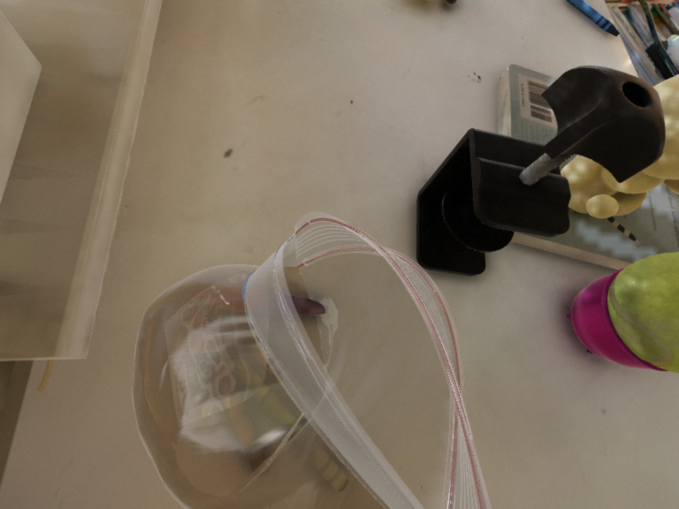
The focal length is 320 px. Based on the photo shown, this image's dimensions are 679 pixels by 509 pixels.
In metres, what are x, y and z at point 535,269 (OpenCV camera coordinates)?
(0.135, 0.010, 0.224)

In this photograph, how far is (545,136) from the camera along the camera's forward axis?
246mm

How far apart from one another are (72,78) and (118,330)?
114 mm

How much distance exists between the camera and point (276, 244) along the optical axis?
0.639ft

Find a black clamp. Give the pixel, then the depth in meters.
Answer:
[454,200], 0.184 meters

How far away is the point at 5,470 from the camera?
138 mm

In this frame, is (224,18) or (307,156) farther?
(224,18)

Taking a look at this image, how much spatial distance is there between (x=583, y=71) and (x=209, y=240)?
0.185 meters

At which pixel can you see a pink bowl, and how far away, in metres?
(599, 340), 0.187 metres

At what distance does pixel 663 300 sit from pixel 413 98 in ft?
0.661

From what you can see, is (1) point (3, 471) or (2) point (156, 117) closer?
(1) point (3, 471)

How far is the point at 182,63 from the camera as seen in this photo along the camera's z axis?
0.741ft

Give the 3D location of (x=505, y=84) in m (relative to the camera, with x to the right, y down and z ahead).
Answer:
(0.137, -0.140, 0.267)

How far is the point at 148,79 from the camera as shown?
0.709 ft

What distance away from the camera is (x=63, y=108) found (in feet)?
0.396

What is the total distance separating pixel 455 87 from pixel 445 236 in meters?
0.142

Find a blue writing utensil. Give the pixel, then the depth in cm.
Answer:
(608, 25), 33.2 cm

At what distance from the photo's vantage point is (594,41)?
0.330m

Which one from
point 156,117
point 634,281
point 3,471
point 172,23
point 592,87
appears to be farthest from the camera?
point 172,23

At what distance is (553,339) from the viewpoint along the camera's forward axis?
20.8cm
